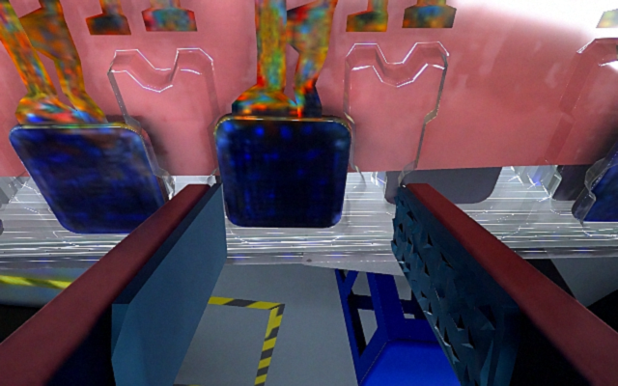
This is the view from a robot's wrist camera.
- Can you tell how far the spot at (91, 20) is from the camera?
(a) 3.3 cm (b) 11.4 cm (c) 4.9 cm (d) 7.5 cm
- (d)
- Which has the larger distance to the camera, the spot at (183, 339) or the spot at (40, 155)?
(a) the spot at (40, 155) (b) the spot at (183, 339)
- (a)
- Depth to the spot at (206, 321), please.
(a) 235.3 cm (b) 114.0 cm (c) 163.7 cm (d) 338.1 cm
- (c)
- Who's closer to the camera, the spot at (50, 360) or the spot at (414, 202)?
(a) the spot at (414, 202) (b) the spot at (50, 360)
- (b)
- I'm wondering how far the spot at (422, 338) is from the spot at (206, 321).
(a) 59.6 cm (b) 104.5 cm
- (b)
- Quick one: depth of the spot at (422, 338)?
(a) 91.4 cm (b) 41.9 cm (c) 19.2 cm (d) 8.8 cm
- (a)
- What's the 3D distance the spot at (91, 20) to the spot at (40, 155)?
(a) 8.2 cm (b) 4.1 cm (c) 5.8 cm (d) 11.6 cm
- (b)
